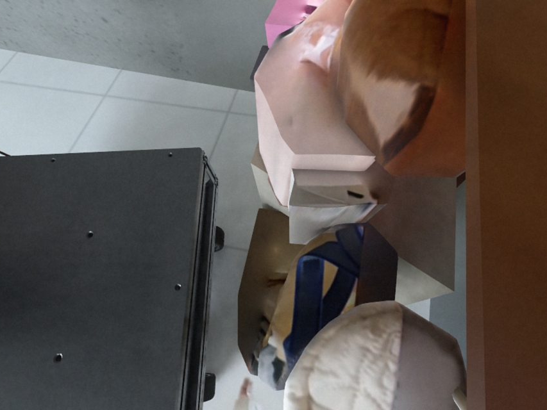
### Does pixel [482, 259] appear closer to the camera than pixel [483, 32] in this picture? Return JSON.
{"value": true}

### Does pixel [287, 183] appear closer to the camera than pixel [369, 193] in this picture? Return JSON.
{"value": false}

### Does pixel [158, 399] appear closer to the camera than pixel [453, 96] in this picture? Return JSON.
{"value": false}

